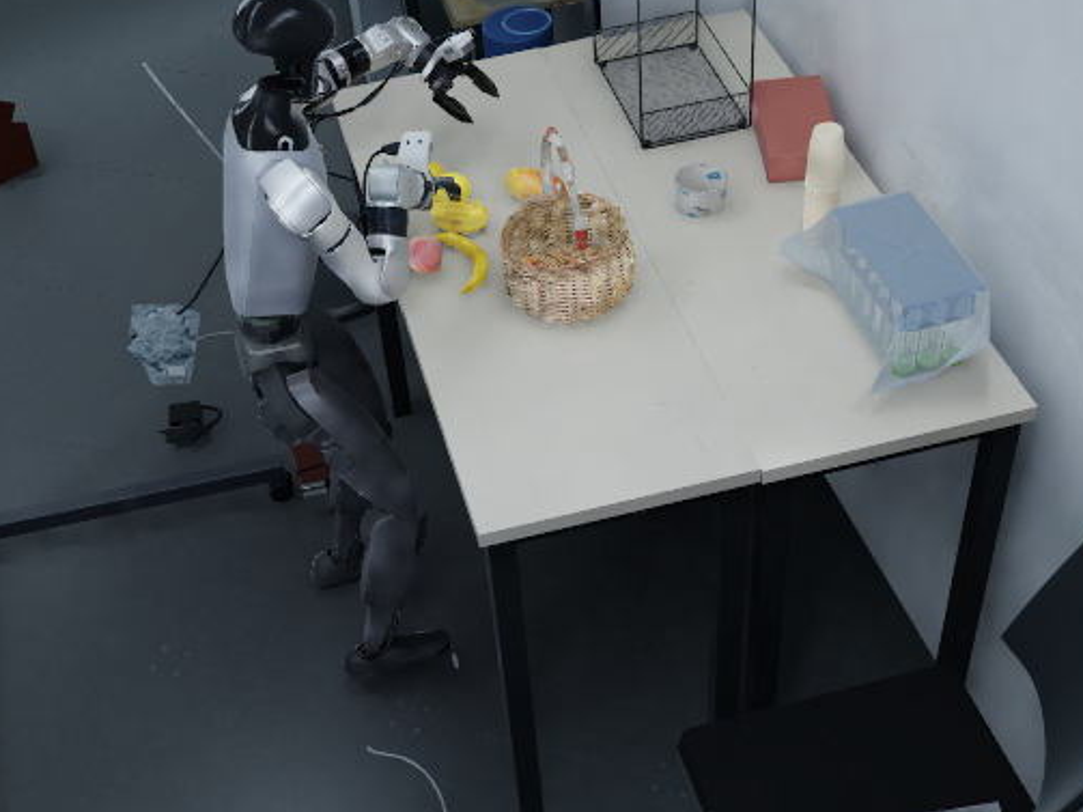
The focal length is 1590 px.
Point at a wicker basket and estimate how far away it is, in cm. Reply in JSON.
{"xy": [601, 287], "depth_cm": 239.1}
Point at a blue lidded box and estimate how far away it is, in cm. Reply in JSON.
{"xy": [892, 281], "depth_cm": 221.4}
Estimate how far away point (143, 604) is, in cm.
319.9
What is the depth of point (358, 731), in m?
2.930
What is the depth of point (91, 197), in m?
4.207
